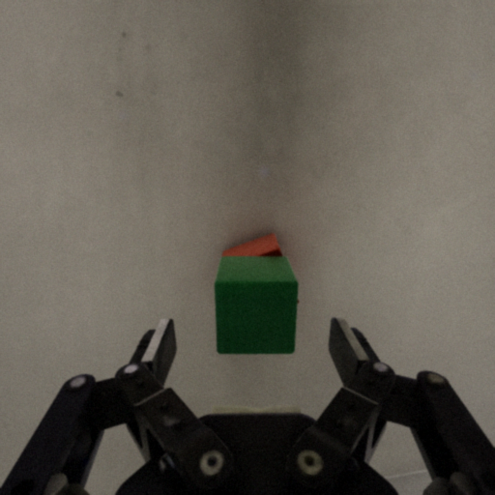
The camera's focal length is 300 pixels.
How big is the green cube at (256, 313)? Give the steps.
Physical span ≈ 6.5 cm
Endpoints: (256, 256), (256, 353)
Apparent span = 353 - 256 = 97 px
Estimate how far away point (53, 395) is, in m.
0.323
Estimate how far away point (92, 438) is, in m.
0.117
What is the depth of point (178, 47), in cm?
23.0
